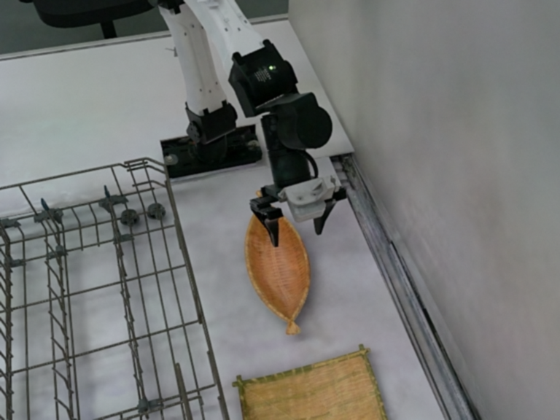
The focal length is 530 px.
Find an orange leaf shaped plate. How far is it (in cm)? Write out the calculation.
Location: (278, 265)
Edges: (248, 274), (310, 274)
Span in the image = 310 − 248 = 62 px
Actual span ≈ 10.5 cm
Depth = focal length × actual span ÷ span in the image = 530 × 10.5 ÷ 62 = 89.8 cm
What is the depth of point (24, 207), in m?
1.027
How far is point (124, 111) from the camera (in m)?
1.190
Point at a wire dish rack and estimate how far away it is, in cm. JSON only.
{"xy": [143, 405], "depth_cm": 75.6}
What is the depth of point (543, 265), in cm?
61.9
